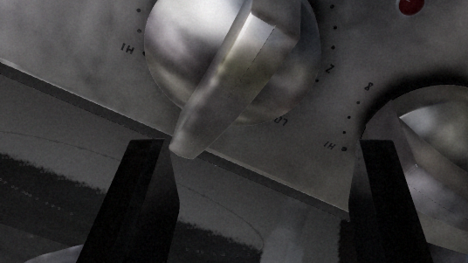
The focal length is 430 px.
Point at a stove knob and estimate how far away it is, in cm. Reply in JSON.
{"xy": [221, 53], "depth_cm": 10.5}
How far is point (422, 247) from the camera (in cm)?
6.7
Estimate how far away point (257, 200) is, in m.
0.21
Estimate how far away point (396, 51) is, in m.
0.14
